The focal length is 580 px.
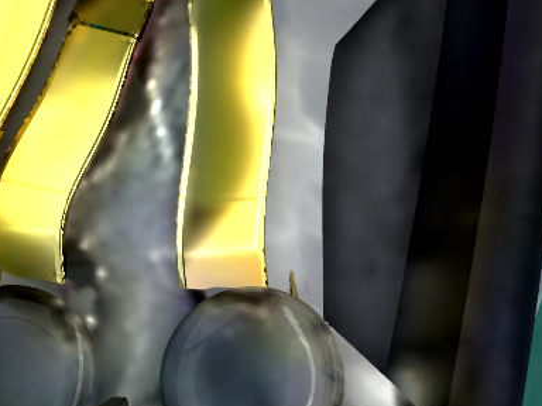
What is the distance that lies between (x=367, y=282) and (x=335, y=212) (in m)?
0.02

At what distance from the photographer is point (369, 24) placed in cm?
14.9

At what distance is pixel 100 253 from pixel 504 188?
0.291 feet

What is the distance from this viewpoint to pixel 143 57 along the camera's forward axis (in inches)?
5.37

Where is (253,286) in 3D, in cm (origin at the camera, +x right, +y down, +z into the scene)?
(-0.4, 1.8, 12.5)

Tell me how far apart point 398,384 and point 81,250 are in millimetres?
76

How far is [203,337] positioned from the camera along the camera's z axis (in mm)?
121

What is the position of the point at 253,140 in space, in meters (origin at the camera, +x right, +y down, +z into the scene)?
(-0.004, -0.014, 0.127)

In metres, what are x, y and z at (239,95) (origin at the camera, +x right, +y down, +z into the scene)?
(-0.007, -0.024, 0.129)

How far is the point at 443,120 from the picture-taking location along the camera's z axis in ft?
0.46

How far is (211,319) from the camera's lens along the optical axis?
12.2 cm

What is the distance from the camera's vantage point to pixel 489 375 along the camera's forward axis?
0.12m

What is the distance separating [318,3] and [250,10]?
1.7cm

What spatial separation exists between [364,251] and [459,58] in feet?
0.17

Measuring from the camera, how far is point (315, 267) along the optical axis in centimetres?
12.8

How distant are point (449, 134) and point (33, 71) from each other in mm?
99

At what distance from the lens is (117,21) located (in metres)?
0.14

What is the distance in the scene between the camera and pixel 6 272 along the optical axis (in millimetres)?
128
